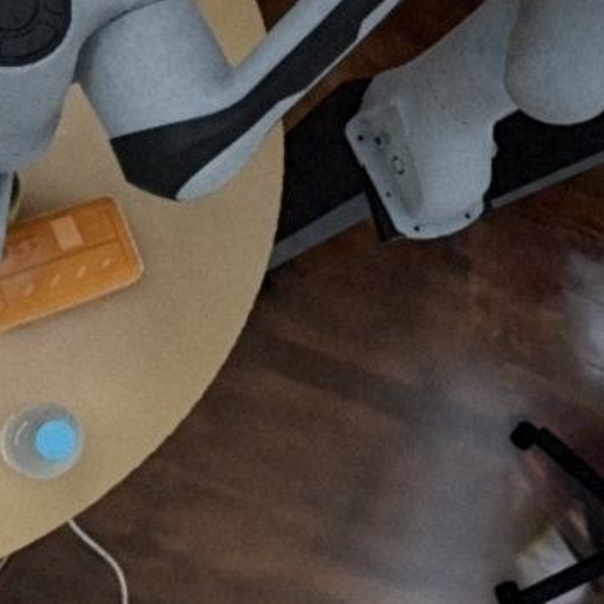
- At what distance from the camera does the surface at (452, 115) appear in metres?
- Roughly 0.921 meters.
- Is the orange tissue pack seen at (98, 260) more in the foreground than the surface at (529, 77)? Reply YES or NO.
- NO
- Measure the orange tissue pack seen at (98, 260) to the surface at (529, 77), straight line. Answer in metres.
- The distance is about 0.453 meters.
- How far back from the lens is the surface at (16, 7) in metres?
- The depth is 0.454 meters.
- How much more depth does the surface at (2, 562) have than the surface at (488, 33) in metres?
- Estimated 0.672 meters.
